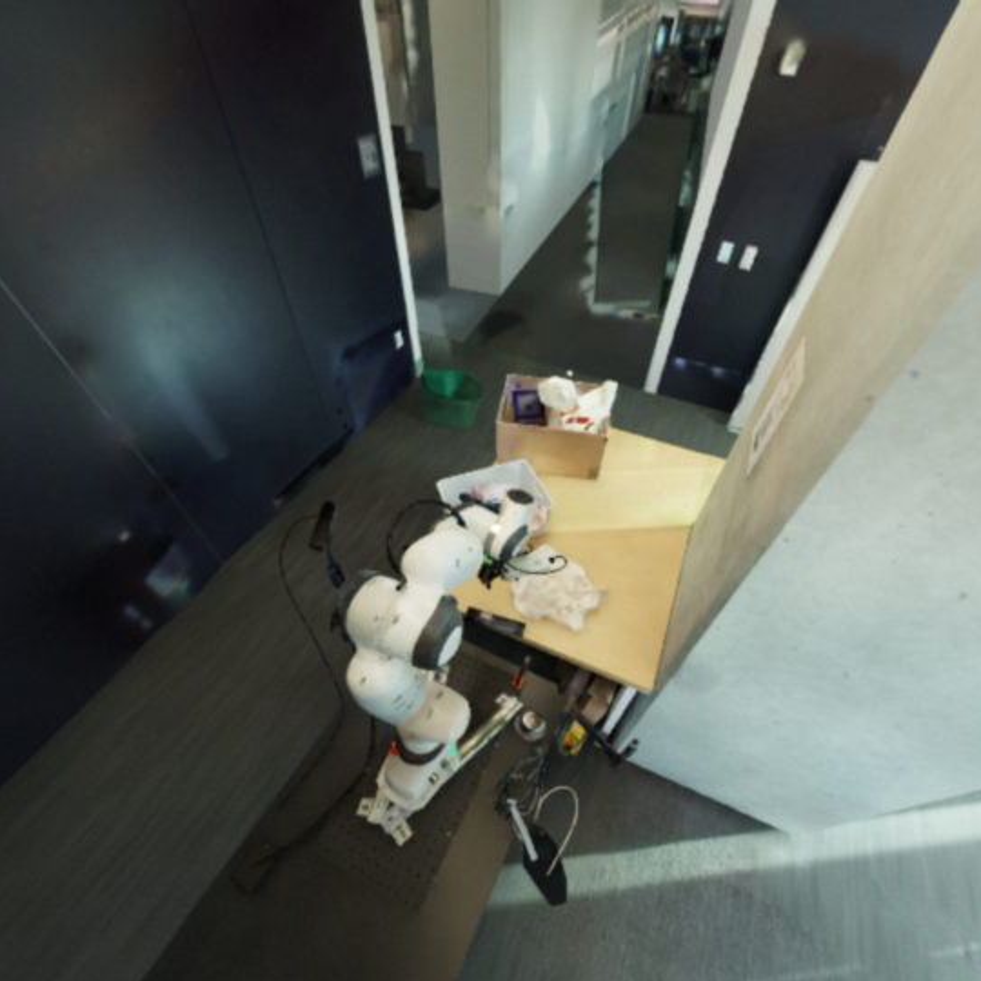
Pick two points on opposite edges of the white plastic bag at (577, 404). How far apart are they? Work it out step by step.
Actual size ≈ 27.6 cm
Opposite edges: (543, 401), (610, 408)
Size in the image = √((610 - 543)² + (408 - 401)²) = 67 px
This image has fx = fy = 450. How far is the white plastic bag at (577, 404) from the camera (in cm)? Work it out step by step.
Depth = focal length × actual size / size in the image = 450 × 27.6 / 67 = 185.4 cm
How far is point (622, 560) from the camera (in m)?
1.746
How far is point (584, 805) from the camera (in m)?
1.836
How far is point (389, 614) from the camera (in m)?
0.688
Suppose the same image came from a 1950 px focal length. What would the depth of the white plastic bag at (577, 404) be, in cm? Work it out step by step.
Depth = focal length × actual size / size in the image = 1950 × 27.6 / 67 = 803.3 cm
